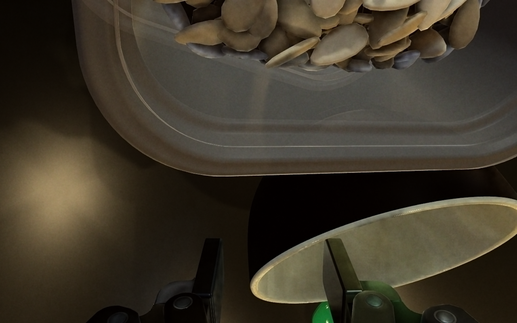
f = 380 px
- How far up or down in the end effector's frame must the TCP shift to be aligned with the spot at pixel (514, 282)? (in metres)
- down 0.137 m
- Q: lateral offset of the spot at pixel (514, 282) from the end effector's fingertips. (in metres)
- right 0.239 m
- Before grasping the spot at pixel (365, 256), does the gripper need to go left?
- nope
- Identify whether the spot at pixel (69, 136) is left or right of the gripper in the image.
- left
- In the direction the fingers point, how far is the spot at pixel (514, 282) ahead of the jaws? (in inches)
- 6.6 in
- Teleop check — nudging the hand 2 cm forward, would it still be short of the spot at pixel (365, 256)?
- yep
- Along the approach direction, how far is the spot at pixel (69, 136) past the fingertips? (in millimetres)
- 19 mm
